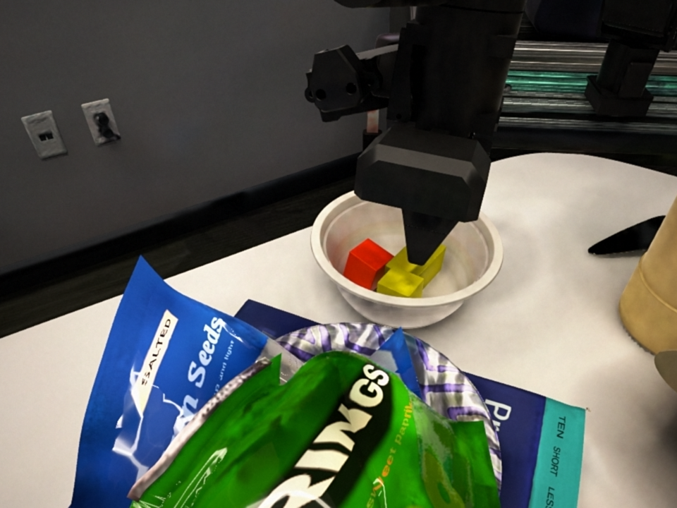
Measured in 3D, the distance from the surface at 4,331 to the surface at 31,389 is 49.9 in.
The camera's distance to the surface at 572,437 comes out to 11.4 in.
Along the camera's viewing axis, the surface at 141,192 is 62.1 in out.
In camera coordinates, the surface at 326,94 has a depth of 10.9 in.
In the real scene, the surface at 326,94 and the surface at 548,298 are separated by 11.0 in, point to point.
In this image, the depth of the surface at 31,389 is roughly 14.6 in.
The photo places the surface at 256,279 at a depth of 18.0 in.
Looking at the surface at 4,331 and the surface at 548,298, the camera sits closer to the surface at 548,298.
